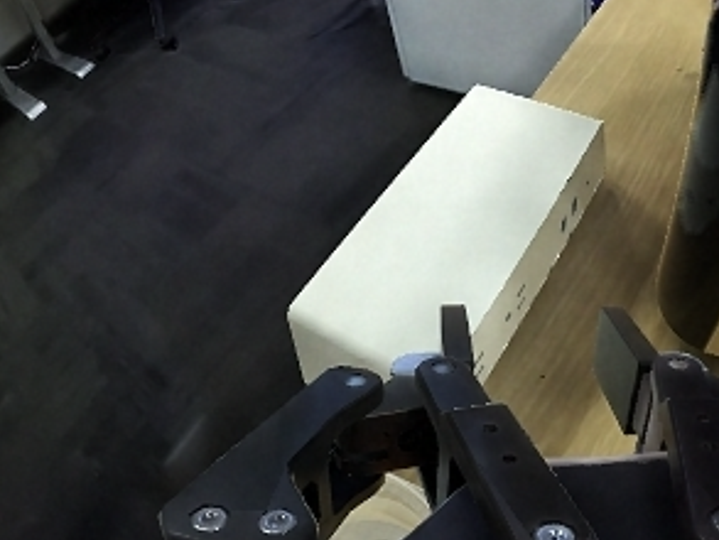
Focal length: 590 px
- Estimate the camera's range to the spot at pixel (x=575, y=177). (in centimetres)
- Roughly 26.6 centimetres from the viewpoint.
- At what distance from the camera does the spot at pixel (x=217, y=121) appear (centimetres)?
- It's 174.4 centimetres away.
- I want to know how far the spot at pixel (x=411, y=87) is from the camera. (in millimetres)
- It's about 1614 millimetres away.
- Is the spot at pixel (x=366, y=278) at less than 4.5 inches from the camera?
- No.
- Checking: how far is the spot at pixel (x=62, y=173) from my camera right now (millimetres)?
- Somewhere near 1814 millimetres.
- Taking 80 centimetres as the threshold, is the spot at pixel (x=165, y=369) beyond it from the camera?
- Yes.
